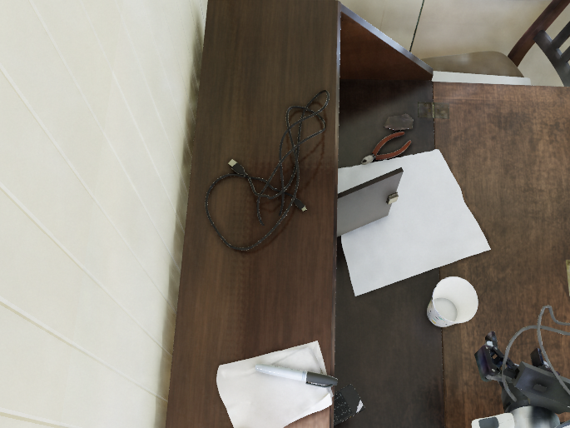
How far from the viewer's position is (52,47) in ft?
2.035

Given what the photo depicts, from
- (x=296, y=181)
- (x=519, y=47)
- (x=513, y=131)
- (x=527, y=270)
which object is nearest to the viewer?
(x=296, y=181)

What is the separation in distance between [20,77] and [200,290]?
26.44 inches

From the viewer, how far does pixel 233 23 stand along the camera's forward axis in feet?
4.535

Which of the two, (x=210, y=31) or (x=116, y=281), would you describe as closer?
(x=116, y=281)

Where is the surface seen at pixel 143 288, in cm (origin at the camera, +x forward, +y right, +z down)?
(101.0, -21.4, 11.2)

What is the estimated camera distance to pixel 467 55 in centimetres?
205.4

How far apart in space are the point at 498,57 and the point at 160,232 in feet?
4.417

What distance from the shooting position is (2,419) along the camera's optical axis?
1.743ft

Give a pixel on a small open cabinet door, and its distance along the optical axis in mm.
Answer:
(378, 205), 1398 mm

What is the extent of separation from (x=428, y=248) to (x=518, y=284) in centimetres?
19.9

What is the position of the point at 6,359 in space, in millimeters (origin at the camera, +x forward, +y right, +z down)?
(537, -227, 118)

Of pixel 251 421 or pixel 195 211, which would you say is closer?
pixel 251 421

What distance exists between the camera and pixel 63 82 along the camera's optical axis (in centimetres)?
65.2

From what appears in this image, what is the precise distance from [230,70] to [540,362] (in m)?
0.788

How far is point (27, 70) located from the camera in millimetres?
567

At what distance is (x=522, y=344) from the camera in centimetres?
139.5

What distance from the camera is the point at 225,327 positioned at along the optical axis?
114.8cm

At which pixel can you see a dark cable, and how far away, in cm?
(235, 165), 125.3 cm

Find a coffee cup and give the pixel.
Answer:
(458, 293)
